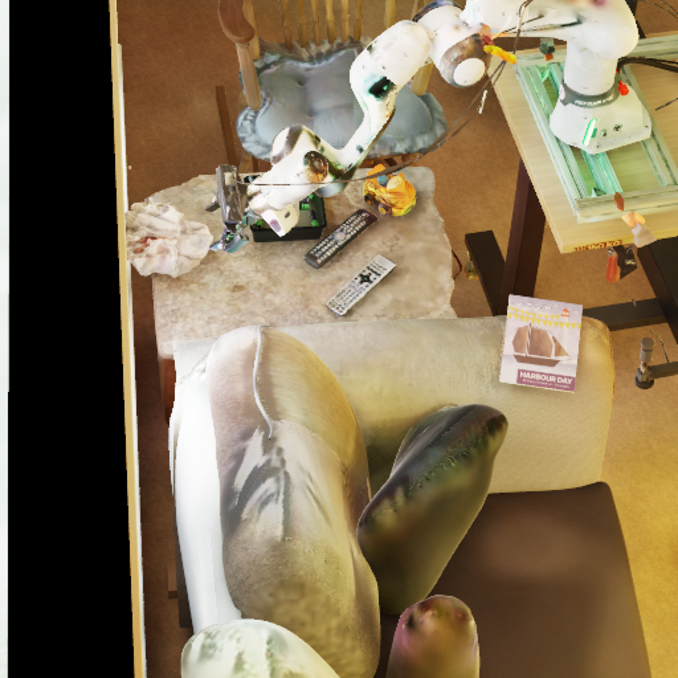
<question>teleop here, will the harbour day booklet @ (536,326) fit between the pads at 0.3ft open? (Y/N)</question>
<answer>N</answer>
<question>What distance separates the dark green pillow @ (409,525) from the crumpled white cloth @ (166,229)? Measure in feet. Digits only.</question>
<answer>3.2</answer>
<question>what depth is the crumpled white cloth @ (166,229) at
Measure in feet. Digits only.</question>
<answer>16.4</answer>
